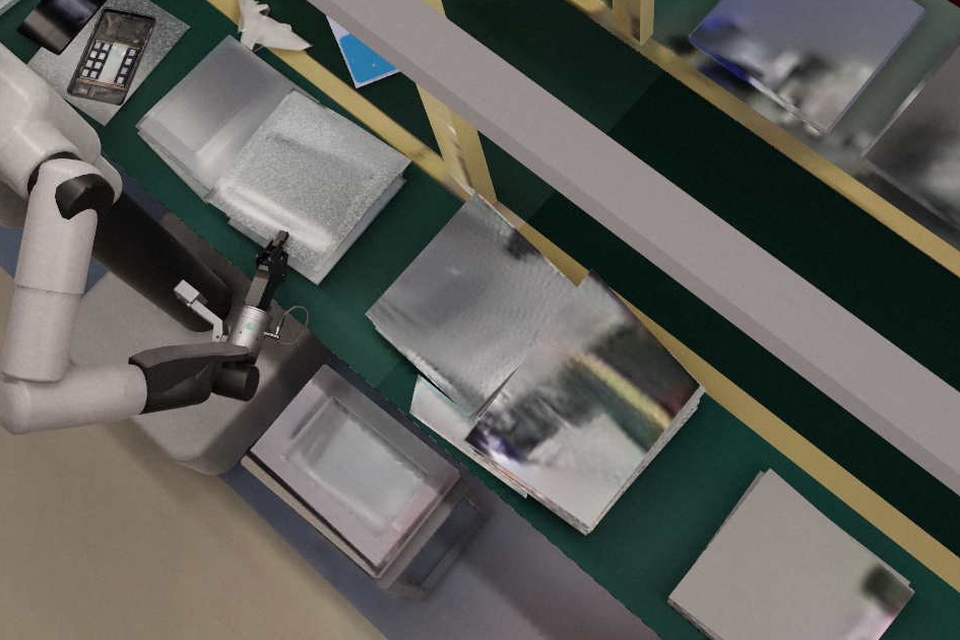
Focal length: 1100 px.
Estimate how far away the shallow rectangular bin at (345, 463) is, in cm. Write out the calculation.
Physical span ≈ 36.4 cm
Opposite edges: (283, 410), (419, 527)
Span in the image = sqrt((419 - 283)^2 + (527 - 410)^2) = 179 px
Distance = focal length * physical span / span in the image = 1100 * 36.4 / 179 = 223.7 cm
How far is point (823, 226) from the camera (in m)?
1.889
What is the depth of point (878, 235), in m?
1.877
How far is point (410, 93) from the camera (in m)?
2.034
